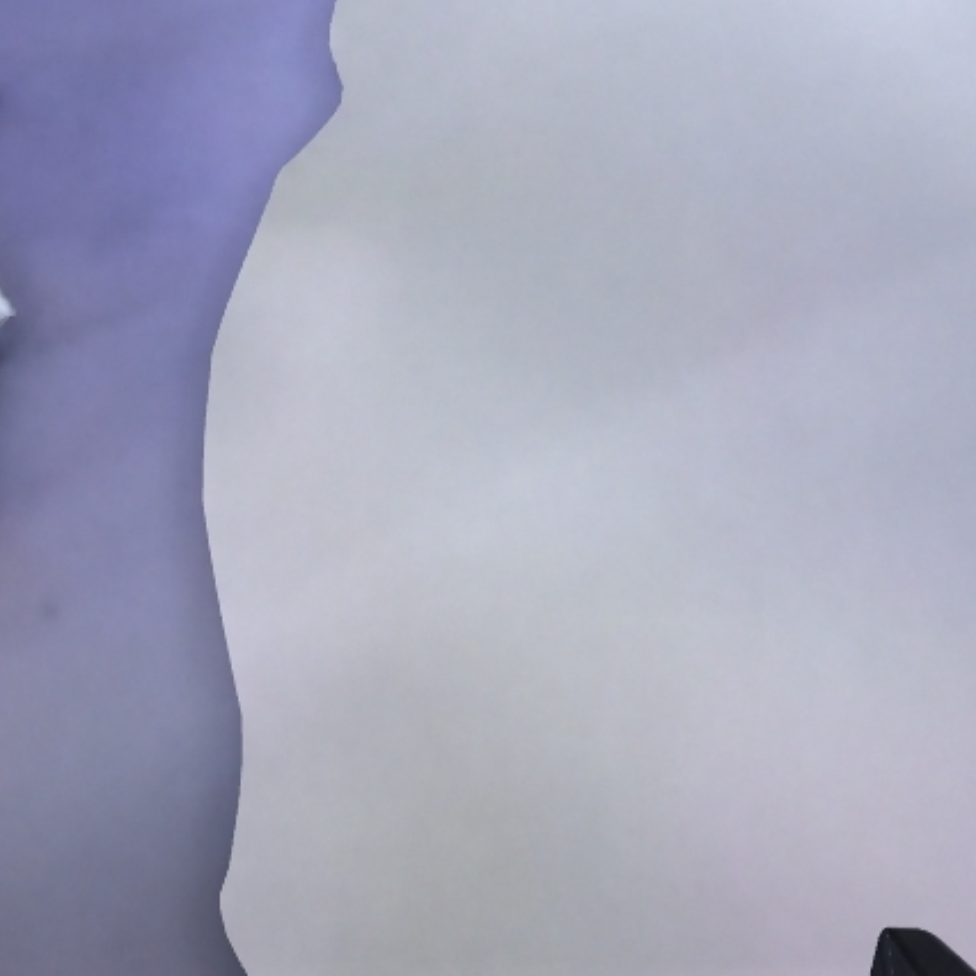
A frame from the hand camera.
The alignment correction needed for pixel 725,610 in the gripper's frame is 0.04m right and 0.06m down.
